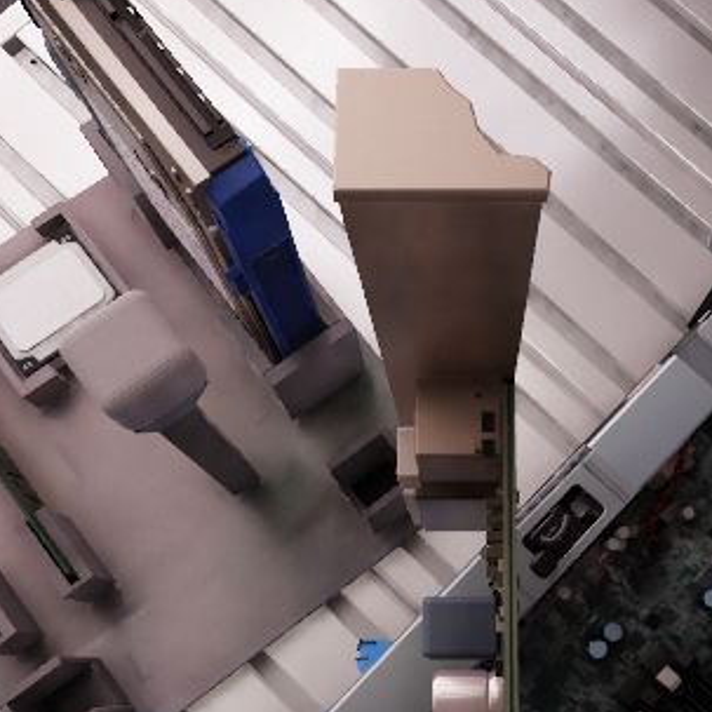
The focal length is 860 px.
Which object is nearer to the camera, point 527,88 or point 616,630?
point 616,630

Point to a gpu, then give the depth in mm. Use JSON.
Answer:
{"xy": [475, 200], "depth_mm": 79}

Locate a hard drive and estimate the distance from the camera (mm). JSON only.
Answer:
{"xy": [90, 38], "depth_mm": 266}

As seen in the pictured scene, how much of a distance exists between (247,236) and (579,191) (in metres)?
0.21

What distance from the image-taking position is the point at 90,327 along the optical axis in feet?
0.83

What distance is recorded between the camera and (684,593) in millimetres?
324

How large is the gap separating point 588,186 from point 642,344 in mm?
81

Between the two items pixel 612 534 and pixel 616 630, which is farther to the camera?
pixel 612 534

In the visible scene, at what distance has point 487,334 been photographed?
0.11 meters

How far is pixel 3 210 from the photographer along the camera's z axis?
43.7 centimetres

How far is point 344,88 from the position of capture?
0.274ft

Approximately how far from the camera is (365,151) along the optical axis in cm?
8.1

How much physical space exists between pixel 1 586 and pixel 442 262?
12.80 inches

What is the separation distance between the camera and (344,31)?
46.4 cm

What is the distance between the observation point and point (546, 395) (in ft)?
1.25

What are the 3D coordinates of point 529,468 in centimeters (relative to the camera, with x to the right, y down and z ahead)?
(7.7, 4.9, 37.0)

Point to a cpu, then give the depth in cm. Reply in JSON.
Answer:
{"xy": [24, 311], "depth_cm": 39.7}

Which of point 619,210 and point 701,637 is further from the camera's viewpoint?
point 619,210

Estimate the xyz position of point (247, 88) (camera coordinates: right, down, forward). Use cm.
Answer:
(-4.8, -12.4, 44.8)

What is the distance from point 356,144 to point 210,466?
0.849 ft
